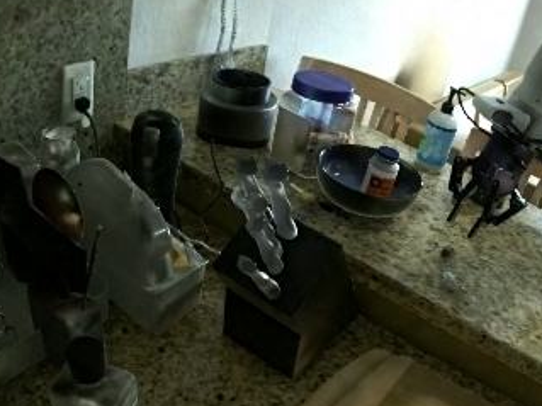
- the clear jar at (294, 124) ↔ the spot at (308, 9) distance: 0.646 meters
- 3D dist the spot at (512, 242) to the spot at (201, 133): 0.637 meters
- camera-nearest of the spot at (304, 29) and the clear jar at (294, 124): the clear jar at (294, 124)
- the spot at (308, 9) depth beyond the spot at (254, 150): 0.397 meters
- the spot at (187, 160) depth: 0.995 meters
